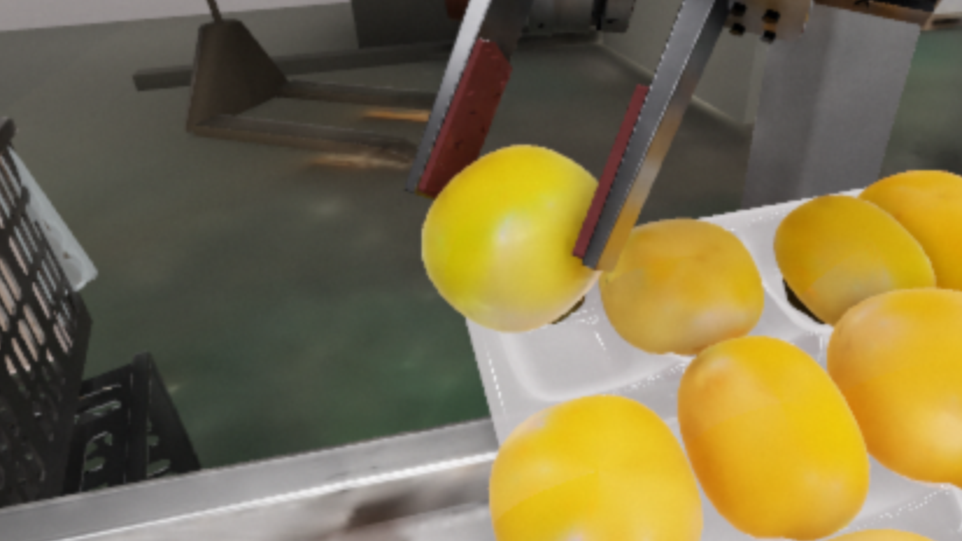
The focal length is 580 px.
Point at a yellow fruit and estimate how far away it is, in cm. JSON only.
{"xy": [529, 269], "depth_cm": 13.5}
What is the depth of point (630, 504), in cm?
12.4
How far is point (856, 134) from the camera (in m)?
0.825
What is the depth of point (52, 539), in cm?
16.1
